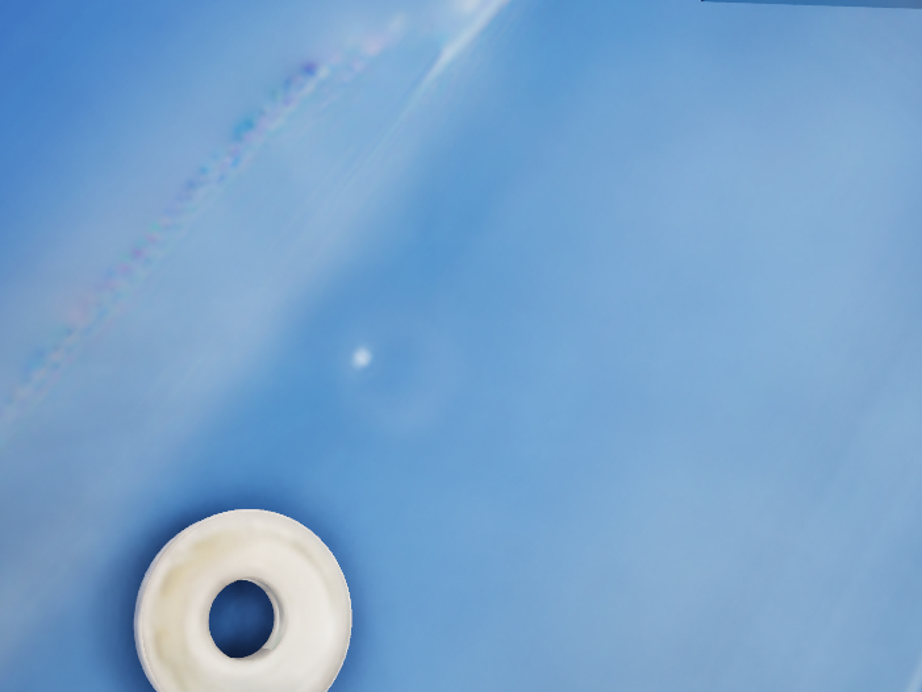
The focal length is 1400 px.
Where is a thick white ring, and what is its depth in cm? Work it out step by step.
Position in the image: (287, 667)
Endpoints: (134, 621), (351, 621)
Apparent size = 351 − 134 = 217 px
Actual size ≈ 3.8 cm
Depth = focal length × actual size ÷ apparent size = 1400 × 3.8 ÷ 217 = 24.5 cm
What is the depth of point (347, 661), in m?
0.257
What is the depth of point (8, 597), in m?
0.247
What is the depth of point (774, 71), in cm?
31.6
